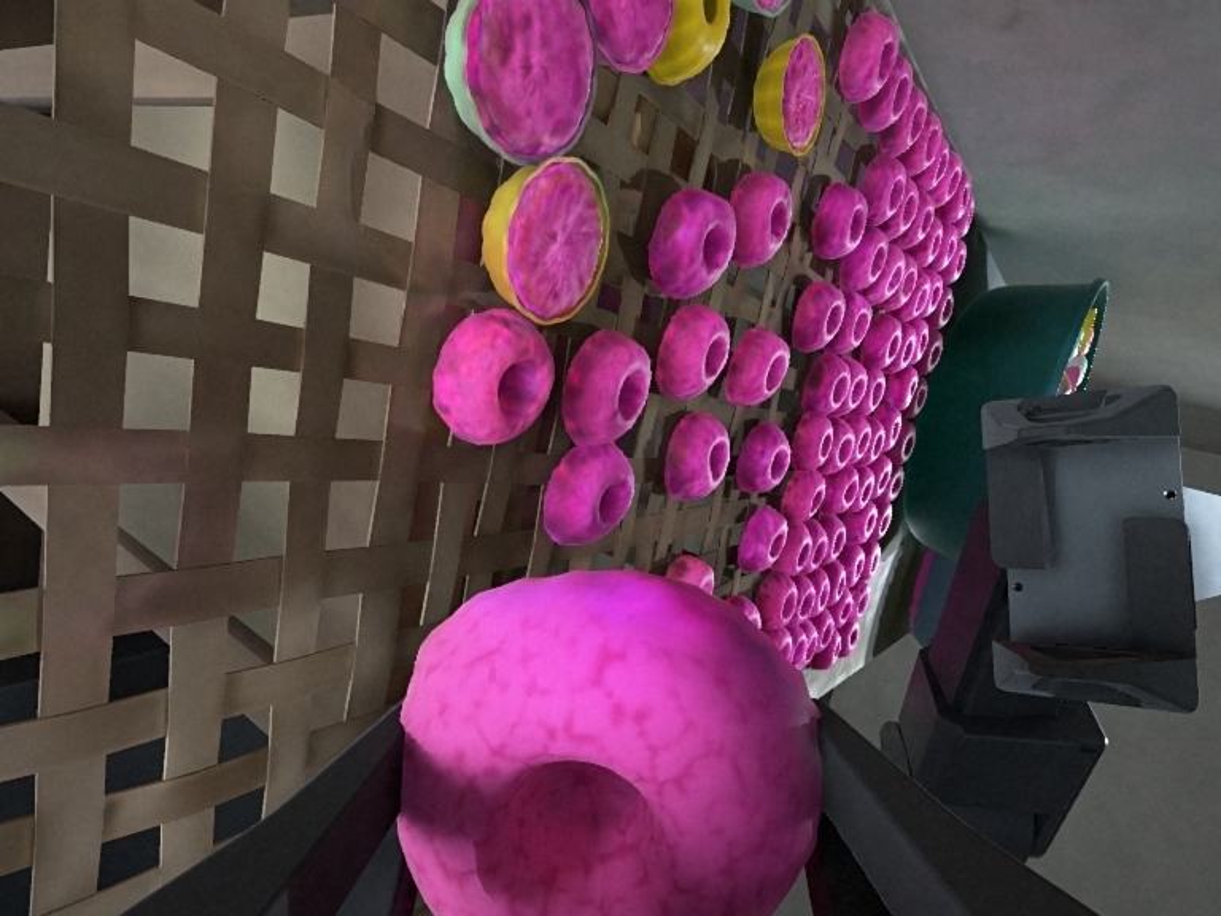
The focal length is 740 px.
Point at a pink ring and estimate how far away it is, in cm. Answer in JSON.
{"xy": [695, 366], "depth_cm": 41.5}
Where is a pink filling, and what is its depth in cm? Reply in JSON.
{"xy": [566, 232], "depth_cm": 29.6}
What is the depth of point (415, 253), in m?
0.275
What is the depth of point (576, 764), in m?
0.101
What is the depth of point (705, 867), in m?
0.081
